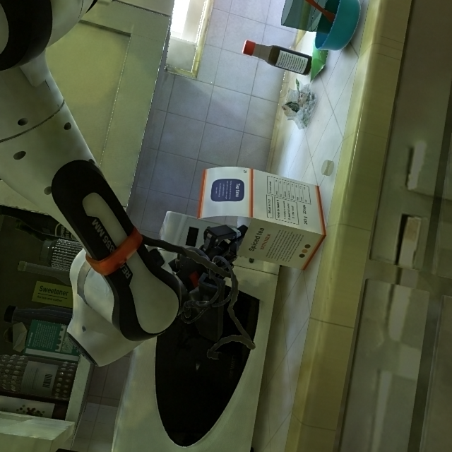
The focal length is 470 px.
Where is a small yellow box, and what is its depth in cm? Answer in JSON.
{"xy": [50, 290], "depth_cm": 111.2}
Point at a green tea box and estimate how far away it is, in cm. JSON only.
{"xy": [45, 346], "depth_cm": 94.2}
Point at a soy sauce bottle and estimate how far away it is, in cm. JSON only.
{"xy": [303, 66], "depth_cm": 112.7}
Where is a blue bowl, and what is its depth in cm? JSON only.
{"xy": [349, 22], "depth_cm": 87.0}
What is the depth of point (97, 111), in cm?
94.2
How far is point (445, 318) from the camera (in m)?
0.793
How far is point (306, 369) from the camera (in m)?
0.744
